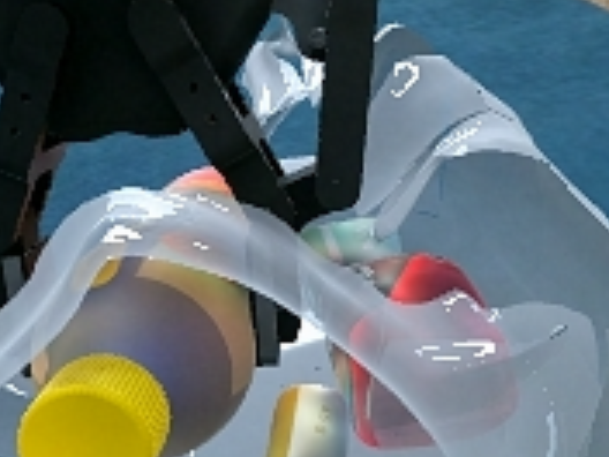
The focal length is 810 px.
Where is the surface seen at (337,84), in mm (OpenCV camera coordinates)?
(8, -36, 207)

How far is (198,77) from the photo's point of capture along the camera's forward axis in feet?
0.662

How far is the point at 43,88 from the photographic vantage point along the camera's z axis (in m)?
0.203

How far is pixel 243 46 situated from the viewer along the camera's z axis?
0.684ft

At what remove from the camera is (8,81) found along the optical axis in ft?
0.664

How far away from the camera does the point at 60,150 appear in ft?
0.764

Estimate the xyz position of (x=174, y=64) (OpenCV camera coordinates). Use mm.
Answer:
(-32, -40, 200)

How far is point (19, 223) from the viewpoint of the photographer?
0.715 feet

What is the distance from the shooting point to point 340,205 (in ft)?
0.704

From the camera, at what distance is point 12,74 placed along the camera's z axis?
202 millimetres

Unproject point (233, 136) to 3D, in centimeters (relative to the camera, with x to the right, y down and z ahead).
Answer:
(-1.8, -2.3, 20.5)

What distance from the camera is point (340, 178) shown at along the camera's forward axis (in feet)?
0.698
